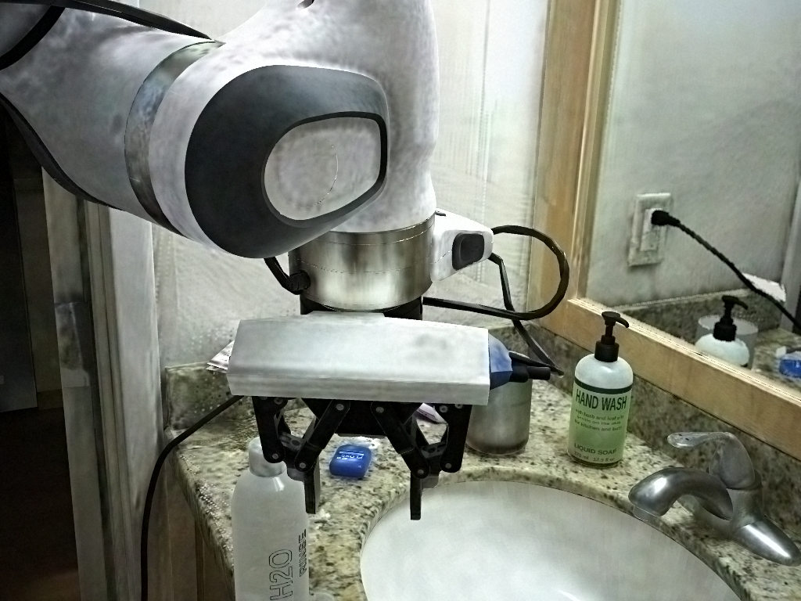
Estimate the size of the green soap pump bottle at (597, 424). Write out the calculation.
Physical span ≈ 12.8 cm
Opposite edges: (592, 466), (605, 362)
Span in the image = sqrt((605 - 592)^2 + (466 - 362)^2) = 105 px
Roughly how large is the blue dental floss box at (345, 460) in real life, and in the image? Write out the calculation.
Physical span ≈ 4.4 cm
Opposite edges: (332, 459), (369, 463)
Span in the image = sqrt((369 - 332)^2 + (463 - 459)^2) = 37 px
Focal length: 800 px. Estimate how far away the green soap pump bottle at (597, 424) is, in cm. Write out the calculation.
Distance = focal length * physical span / span in the image = 800 * 12.8 / 105 = 97.5 cm
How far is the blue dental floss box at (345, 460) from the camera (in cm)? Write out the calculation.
Distance = focal length * physical span / span in the image = 800 * 4.4 / 37 = 95.1 cm
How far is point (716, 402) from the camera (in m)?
0.911
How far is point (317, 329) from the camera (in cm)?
42.2
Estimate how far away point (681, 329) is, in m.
0.969
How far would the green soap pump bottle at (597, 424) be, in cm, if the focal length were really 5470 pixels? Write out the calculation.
Distance = focal length * physical span / span in the image = 5470 * 12.8 / 105 = 666.8 cm
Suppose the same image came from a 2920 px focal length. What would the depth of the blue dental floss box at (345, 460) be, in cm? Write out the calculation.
Distance = focal length * physical span / span in the image = 2920 * 4.4 / 37 = 347.2 cm
